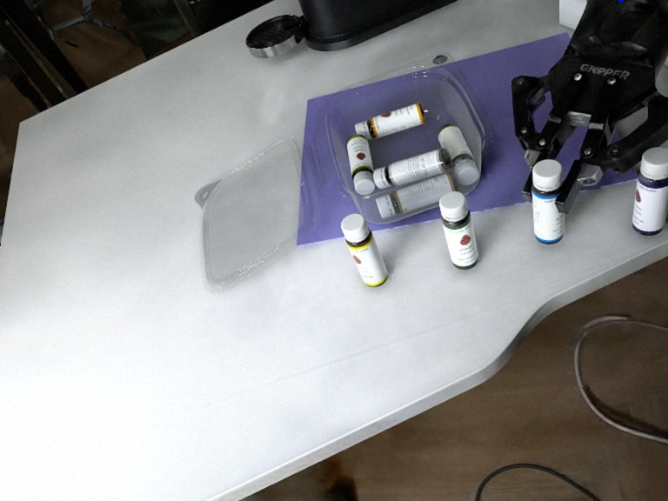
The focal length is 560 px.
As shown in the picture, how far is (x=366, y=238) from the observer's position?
466mm

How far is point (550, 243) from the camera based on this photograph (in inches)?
18.46

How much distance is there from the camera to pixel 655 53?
0.419 meters

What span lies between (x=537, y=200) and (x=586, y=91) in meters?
0.095

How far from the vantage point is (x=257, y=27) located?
33.52 inches

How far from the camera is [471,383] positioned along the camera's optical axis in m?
0.439

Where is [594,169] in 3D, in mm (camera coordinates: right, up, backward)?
(197, 62, -423)

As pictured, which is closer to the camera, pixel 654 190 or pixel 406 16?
pixel 654 190

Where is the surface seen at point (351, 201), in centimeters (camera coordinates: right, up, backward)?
(1.9, 5.2, -59.1)

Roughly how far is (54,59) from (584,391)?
1589 millimetres

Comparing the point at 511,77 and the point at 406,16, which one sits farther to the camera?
the point at 406,16

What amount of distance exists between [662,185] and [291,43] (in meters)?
0.552

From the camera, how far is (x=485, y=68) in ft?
2.190

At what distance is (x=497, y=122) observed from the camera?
0.600m

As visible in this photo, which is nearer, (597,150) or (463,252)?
(597,150)

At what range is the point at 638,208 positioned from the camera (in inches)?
17.45

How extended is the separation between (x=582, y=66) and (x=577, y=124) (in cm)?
4.6
